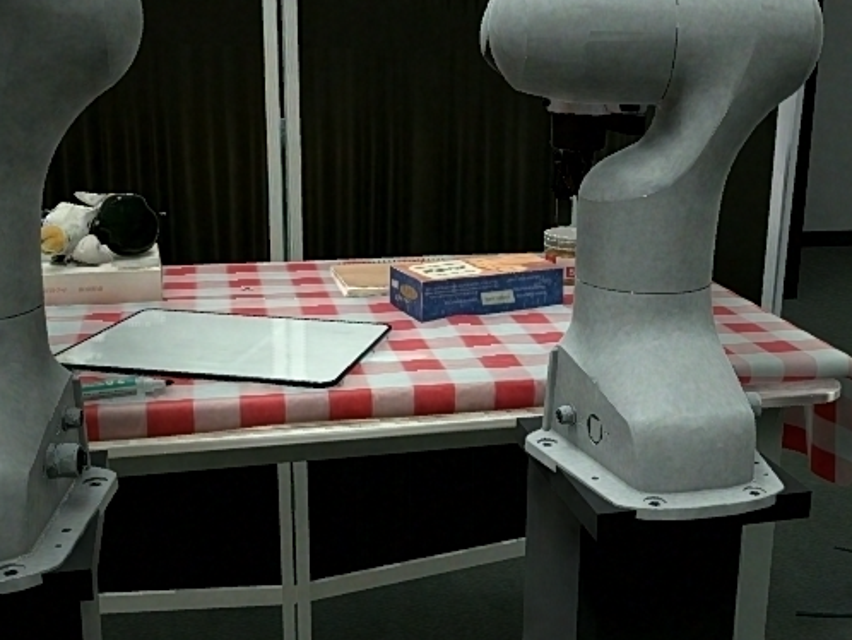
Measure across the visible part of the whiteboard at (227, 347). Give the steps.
Real size ≈ 30.6 cm
Edges: (85, 338), (365, 356)
Apparent size = √((365 − 85)² + (356 − 338)²) = 281 px
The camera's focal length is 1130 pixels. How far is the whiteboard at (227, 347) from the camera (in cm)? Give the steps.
Depth = focal length × real size / apparent size = 1130 × 30.6 / 281 = 123.1 cm
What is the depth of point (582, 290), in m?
0.891
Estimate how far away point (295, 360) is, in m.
1.163
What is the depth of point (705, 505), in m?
0.806
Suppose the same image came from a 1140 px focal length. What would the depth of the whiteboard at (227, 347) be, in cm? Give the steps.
Depth = focal length × real size / apparent size = 1140 × 30.6 / 281 = 124.1 cm
